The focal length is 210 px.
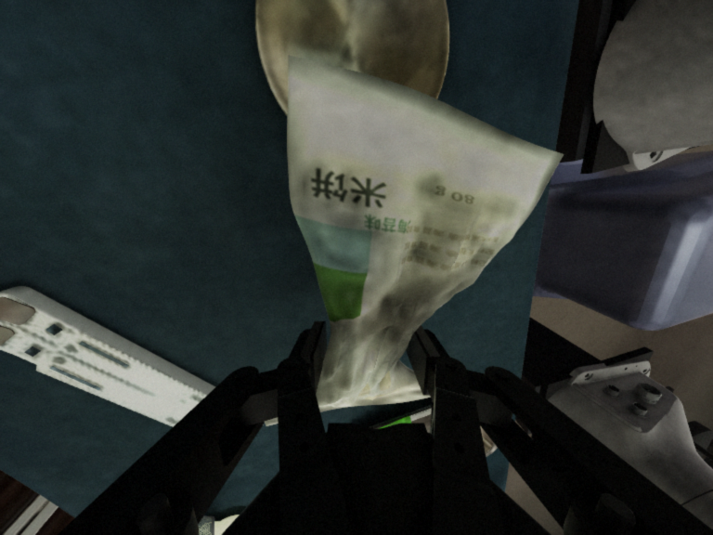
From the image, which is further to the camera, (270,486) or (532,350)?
(532,350)

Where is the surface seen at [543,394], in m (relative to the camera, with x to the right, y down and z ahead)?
(0.327, 0.221, 0.360)

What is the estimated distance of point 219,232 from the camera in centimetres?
19.2

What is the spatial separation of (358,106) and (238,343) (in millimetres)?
257

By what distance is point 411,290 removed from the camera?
92 mm

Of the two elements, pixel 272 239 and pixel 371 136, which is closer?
pixel 371 136

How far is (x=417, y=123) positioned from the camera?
78mm

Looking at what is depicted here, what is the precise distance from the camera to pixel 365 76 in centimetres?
7.0

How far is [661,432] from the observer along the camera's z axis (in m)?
0.284

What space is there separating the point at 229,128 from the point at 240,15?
0.072 m

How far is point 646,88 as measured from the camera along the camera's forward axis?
172 mm

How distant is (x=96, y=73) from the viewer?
14.4 cm

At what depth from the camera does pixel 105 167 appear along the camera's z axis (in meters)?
0.163

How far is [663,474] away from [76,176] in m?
0.692

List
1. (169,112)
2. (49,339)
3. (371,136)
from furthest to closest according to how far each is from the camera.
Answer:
(49,339) > (169,112) > (371,136)

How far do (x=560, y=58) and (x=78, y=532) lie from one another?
14.52 inches

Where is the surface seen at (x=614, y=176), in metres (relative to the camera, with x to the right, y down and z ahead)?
(0.430, -0.153, 0.344)
